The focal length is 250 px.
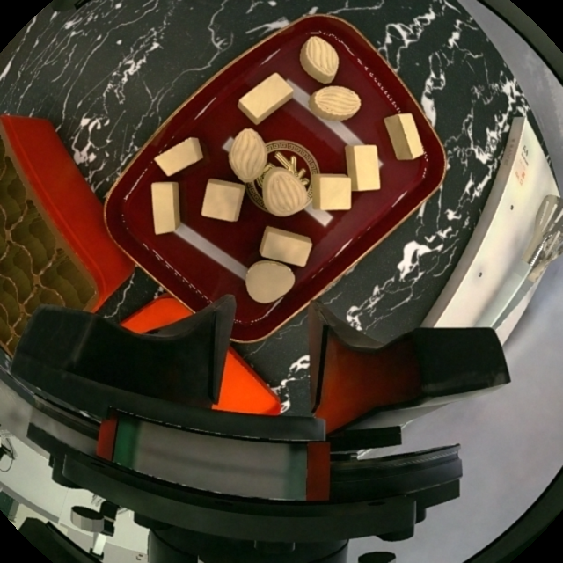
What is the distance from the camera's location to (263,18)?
0.374 ft

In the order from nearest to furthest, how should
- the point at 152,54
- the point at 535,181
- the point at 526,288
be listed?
the point at 152,54 < the point at 535,181 < the point at 526,288

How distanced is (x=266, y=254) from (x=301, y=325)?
83 mm

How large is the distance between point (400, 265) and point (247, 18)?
0.251 metres

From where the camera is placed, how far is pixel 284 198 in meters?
0.160

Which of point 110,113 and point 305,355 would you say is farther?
point 305,355

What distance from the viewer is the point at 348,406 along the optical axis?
0.208 feet

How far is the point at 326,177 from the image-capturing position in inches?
6.20

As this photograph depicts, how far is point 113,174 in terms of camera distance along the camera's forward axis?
15.3 centimetres

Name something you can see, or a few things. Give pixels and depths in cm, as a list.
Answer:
- cream rounded chocolate (259, 280): 18.3 cm
- cream block chocolate (277, 244): 17.5 cm
- red chocolate box (60, 191): 11.7 cm
- cream rectangular block (256, 109): 13.4 cm
- cream oval confection (251, 153): 14.6 cm

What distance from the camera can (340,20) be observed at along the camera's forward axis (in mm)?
104

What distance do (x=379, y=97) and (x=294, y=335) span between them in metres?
0.222

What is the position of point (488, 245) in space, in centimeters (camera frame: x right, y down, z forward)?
(21.5, -3.7, 19.5)

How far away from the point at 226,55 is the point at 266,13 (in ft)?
0.170

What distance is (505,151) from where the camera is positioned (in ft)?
0.553

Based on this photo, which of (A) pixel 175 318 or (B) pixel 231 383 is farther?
(B) pixel 231 383

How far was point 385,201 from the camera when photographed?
184 mm

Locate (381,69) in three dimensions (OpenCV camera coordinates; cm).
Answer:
(7.4, -15.8, 12.8)
